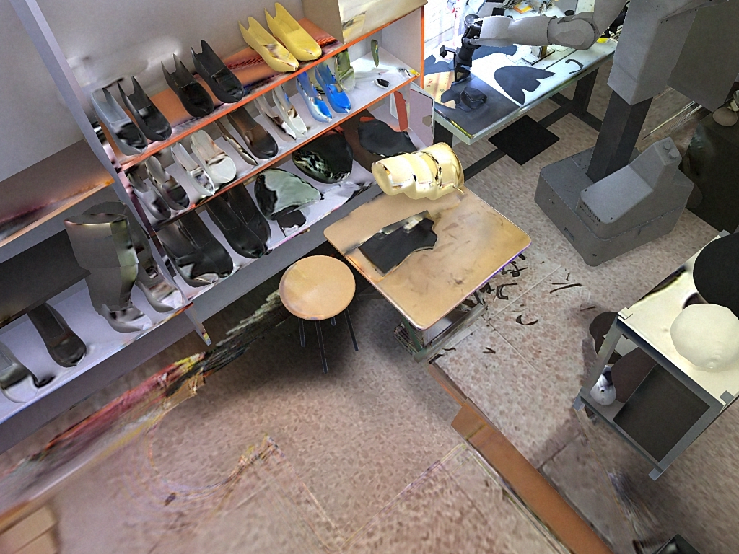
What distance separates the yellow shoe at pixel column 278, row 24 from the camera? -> 231 centimetres
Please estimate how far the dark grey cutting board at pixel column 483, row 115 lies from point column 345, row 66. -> 58 centimetres
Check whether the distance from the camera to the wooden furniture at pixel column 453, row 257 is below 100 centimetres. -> No
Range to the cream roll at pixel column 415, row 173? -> 254 centimetres
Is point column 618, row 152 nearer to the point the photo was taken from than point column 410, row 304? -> No
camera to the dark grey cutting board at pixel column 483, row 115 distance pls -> 268 centimetres
